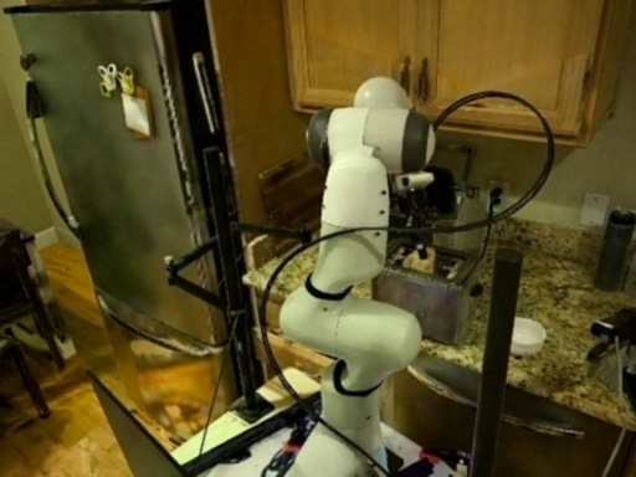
Which would the camera see as farther away: the fridge door at x=122, y=183 or the surface at x=529, y=44? Answer in JSON.
=> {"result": "fridge door at x=122, y=183"}
Which would the camera see as farther away: the surface at x=468, y=321 or the surface at x=485, y=177? Answer in JSON.
=> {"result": "surface at x=485, y=177"}
Which would the camera see as farther away: the chair at x=32, y=386 or the grey water bottle at x=619, y=251? Answer in JSON.
=> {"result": "chair"}
